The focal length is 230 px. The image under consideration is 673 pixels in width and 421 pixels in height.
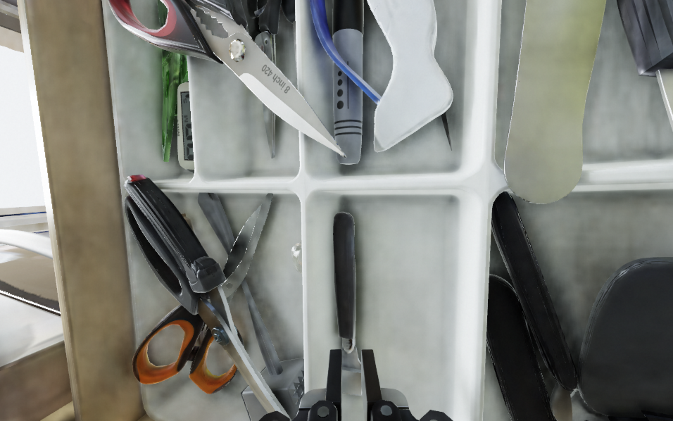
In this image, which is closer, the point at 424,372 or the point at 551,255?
the point at 551,255

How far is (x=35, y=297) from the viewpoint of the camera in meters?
0.32

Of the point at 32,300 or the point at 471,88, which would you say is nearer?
the point at 471,88

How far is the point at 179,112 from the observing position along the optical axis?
0.732 ft

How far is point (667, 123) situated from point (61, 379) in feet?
1.52

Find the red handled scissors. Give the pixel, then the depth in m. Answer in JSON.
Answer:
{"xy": [229, 5], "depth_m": 0.135}

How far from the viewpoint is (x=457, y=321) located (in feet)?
0.49

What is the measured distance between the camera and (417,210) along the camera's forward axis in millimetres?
161

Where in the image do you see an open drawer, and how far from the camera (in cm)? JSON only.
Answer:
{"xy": [73, 39], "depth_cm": 18.8}

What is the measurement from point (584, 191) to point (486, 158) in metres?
0.07

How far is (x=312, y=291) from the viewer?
152mm

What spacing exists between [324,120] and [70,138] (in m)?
0.20

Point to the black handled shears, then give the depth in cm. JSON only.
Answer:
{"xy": [189, 264], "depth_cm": 16.8}

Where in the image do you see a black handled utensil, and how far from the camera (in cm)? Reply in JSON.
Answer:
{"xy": [340, 250], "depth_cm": 17.1}

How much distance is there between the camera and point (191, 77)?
0.554ft

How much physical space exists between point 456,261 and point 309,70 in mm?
152

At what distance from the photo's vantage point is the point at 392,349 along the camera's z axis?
18.0 centimetres

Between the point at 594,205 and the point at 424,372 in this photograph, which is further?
the point at 424,372

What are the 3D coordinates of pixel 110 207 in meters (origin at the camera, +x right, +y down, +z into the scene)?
(-0.200, -0.004, 0.214)

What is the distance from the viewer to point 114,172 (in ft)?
0.71

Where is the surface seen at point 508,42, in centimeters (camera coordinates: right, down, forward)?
(10.1, -9.9, 12.9)
